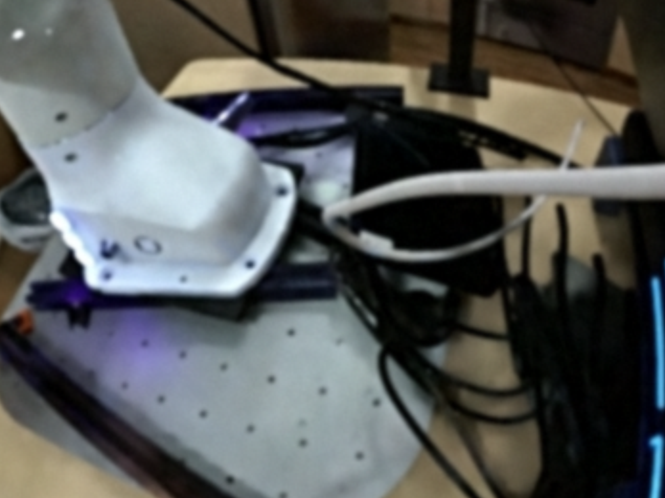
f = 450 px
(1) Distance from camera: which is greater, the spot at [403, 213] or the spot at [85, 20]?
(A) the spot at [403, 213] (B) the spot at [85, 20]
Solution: A
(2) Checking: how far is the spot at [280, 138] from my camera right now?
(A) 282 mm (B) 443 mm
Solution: B
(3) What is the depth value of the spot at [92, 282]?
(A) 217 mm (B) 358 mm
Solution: B
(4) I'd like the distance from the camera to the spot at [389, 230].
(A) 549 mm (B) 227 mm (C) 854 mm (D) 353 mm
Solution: D
